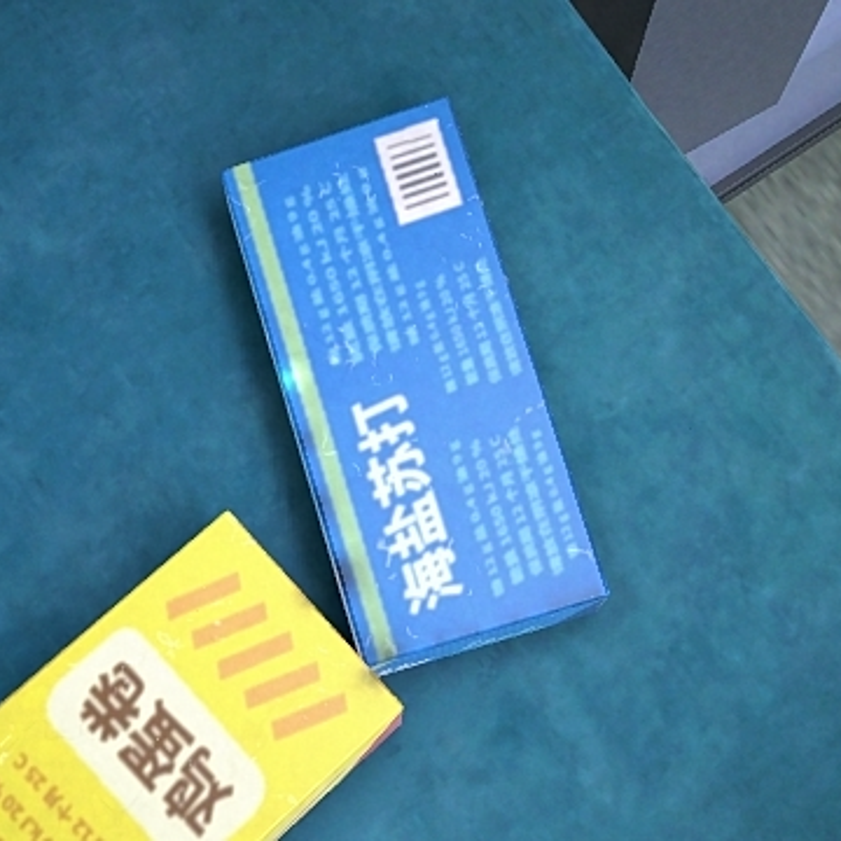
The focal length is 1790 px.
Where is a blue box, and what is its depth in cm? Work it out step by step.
Location: (431, 349)
Opposite edges: (325, 135), (490, 642)
Span in the image = sqrt((490 - 325)^2 + (642 - 135)^2) = 533 px
Real span ≈ 22.3 cm
Distance = focal length * real span / span in the image = 1790 * 22.3 / 533 = 74.9 cm
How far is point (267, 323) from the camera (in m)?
0.734
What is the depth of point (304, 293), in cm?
73.7
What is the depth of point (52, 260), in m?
0.790
